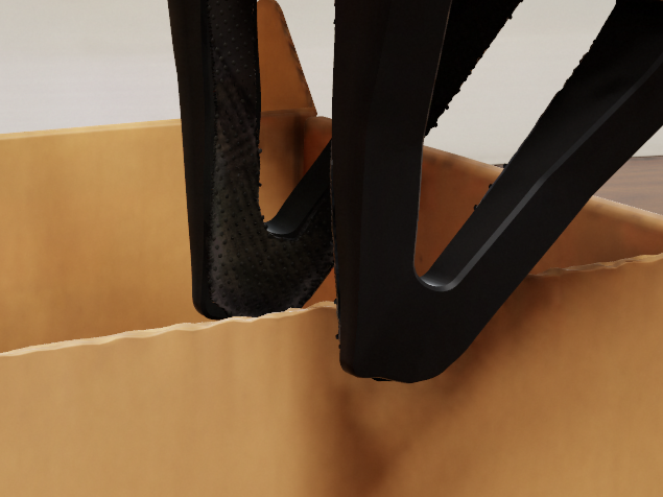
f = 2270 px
[request] nearer the camera? the spot at pixel x=376, y=238 or the spot at pixel x=565, y=67
[reply] That would be the spot at pixel x=376, y=238.
[request] farther from camera: the spot at pixel x=88, y=119 or the spot at pixel x=170, y=151?
[reply] the spot at pixel x=88, y=119
[request] Depth of the spot at pixel x=180, y=269 from the viewer?
[reply] 463 mm, roughly.
[request] Roughly how far is the spot at pixel x=597, y=409 from the spot at pixel x=376, y=238 in the actual scene?
[reply] Close to 74 mm.
[request] Tell me how far into the scene the spot at pixel x=226, y=465 sits, measured from the camera.
[reply] It's roughly 315 mm from the lens.
[request] Taking depth into account, what's the distance between the spot at pixel x=565, y=67 and the spot at pixel x=88, y=119?
[reply] About 199 mm apart.
[request] Please verify whether the lens is less than 700 mm from the spot at pixel x=597, y=409.
[reply] Yes
